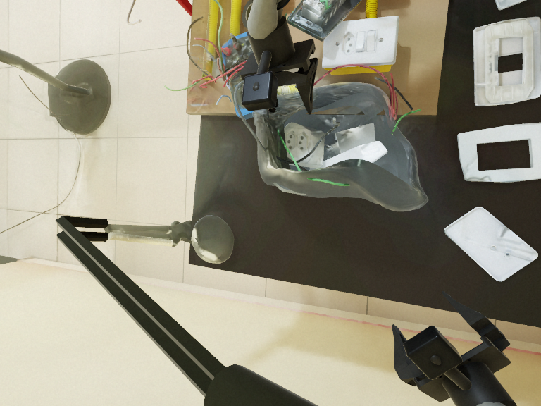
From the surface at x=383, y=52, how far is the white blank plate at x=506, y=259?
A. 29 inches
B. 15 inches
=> B.
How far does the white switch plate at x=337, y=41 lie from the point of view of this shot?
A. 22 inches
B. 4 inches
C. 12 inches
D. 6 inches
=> A.
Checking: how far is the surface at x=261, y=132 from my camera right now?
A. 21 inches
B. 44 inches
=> A.
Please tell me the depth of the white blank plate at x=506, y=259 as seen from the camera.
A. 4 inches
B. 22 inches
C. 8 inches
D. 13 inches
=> B.
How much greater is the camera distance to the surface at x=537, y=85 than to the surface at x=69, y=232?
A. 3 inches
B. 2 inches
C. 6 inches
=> A.
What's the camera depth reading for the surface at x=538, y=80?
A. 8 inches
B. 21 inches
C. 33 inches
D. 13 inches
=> B.
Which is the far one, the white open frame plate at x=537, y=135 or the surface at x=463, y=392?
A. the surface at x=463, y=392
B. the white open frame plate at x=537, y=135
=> B.
